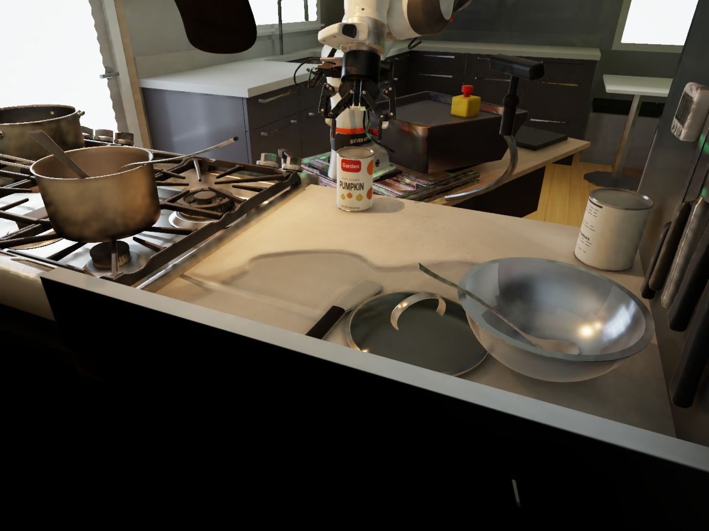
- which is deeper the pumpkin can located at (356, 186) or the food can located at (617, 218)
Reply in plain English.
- Probably the pumpkin can.
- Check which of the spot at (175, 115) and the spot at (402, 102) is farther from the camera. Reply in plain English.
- The spot at (175, 115).
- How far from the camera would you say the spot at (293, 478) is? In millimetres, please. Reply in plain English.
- That's 533mm.
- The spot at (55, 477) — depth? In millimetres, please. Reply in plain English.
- Looks like 858mm.
